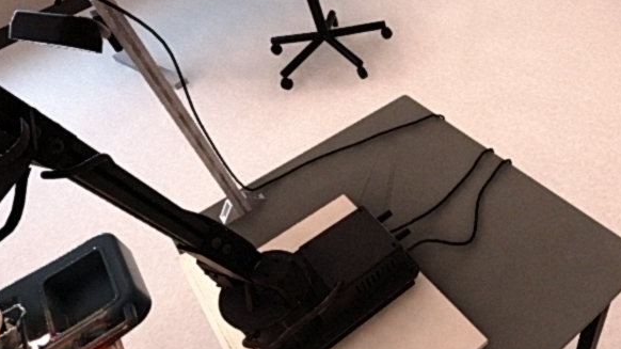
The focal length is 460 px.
What's the distance to point (489, 107) from the camera position in feet?
Answer:
5.8
What's the distance to point (290, 132) from the camera position in feet?
Answer:
6.8
What's the distance to point (396, 320) from the camera position in feet?
Answer:
1.7
What's the distance to point (529, 155) from the camera position in feet?
Answer:
5.0
What's the distance to point (529, 114) from the camera position in feet?
Answer:
5.5
What's the distance to point (212, 332) from the camera position in feet?
Answer:
4.8
How far is point (58, 342) from me, looking through this camera in feet?
Answer:
2.1
How far apart, point to point, are point (529, 155) and point (529, 114) in feet?
Answer:
0.8
